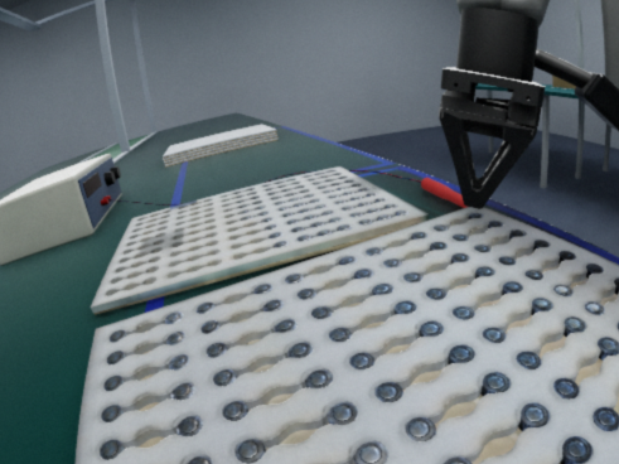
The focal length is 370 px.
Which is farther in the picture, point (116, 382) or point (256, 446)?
point (116, 382)

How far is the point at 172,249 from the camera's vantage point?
352 mm

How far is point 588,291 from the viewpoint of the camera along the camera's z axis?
0.534 feet

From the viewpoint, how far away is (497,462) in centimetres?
9.5

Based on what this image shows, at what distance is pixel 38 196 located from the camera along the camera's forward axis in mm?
438

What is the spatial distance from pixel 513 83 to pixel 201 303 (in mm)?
233

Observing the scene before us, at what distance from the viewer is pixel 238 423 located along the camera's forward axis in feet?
0.432

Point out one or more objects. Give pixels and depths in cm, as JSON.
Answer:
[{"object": "white rectangular slab", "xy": [214, 226], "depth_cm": 39.2}, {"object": "small dark disc", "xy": [581, 452], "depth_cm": 8.5}, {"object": "small metallic disc", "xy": [532, 412], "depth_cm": 10.8}, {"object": "beige instrument box", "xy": [37, 220], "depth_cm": 44.7}, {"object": "small grey disc", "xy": [420, 433], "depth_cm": 11.4}]

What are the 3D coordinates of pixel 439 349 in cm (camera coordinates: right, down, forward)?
(5.7, 5.2, 15.2)

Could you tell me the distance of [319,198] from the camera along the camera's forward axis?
41.7 cm

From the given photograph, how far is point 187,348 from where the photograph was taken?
0.182 m

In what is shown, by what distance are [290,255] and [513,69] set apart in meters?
0.220

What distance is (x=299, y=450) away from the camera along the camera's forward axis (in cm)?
11.6

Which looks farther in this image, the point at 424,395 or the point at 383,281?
the point at 383,281

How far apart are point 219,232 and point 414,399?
28.1 centimetres

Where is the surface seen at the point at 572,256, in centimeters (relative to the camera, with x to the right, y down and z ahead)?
(17.0, 1.4, 19.7)

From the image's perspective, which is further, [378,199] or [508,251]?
[378,199]

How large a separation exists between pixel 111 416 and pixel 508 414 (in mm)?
169
